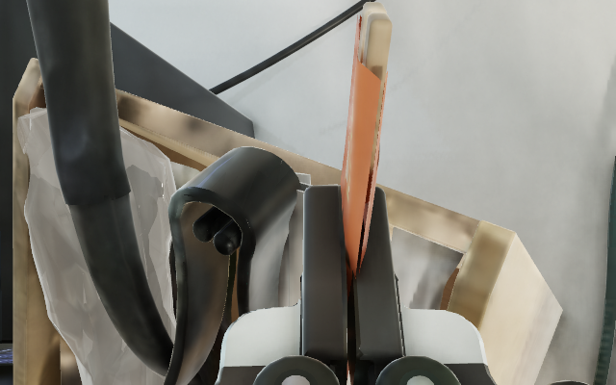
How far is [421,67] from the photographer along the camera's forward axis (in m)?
0.603

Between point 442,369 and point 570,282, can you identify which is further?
point 570,282

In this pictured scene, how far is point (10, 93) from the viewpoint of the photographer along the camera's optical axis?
346 millimetres

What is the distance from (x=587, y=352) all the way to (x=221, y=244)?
431mm

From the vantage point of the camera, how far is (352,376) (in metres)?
0.103

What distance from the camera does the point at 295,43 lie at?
0.645 metres

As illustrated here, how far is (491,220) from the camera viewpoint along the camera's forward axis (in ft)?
1.810

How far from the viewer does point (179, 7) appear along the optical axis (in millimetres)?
722

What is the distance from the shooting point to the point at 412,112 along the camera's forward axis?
597mm

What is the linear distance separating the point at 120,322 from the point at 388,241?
0.419 ft

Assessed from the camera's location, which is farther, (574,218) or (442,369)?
(574,218)

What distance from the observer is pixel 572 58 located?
0.555m

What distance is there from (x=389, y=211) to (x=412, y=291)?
24 millimetres

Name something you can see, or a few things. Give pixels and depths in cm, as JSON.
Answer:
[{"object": "black utensils", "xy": [236, 210], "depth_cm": 15.1}]

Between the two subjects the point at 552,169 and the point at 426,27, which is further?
the point at 426,27

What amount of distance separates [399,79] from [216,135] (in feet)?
1.450

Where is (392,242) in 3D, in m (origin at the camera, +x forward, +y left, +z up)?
(0.172, -0.022, -0.013)

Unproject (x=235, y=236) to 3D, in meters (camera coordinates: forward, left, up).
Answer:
(0.161, 0.018, -0.011)
